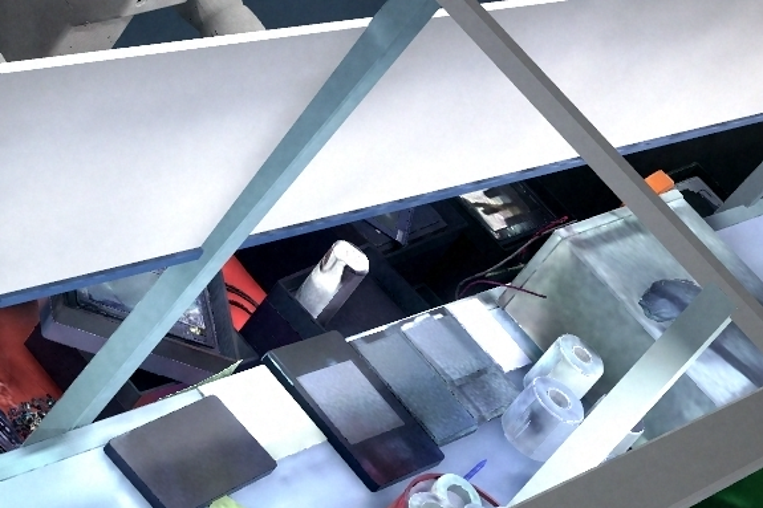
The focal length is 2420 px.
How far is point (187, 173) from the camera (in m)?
2.700
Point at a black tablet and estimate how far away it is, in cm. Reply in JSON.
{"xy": [189, 467], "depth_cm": 309.4}
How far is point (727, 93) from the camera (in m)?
3.949
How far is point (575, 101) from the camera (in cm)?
344.1
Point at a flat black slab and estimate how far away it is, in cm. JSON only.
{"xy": [321, 372], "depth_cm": 342.0}
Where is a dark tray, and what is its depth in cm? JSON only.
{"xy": [51, 326], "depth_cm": 364.0}
